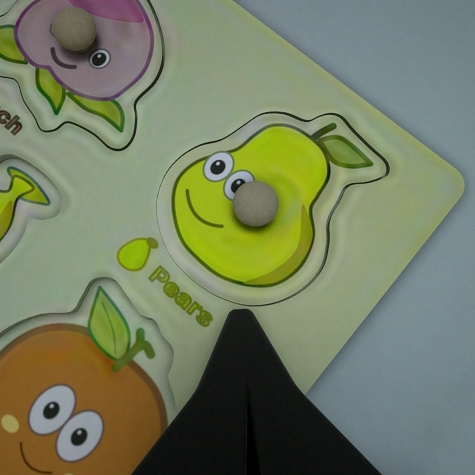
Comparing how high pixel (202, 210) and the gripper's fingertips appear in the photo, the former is higher.
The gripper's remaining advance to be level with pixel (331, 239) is 3.2 cm.
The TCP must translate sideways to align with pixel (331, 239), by 2.6 cm right.
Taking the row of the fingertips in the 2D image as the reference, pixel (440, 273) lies above it.
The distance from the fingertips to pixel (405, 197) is 6.3 cm.
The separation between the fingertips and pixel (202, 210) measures 4.0 cm.
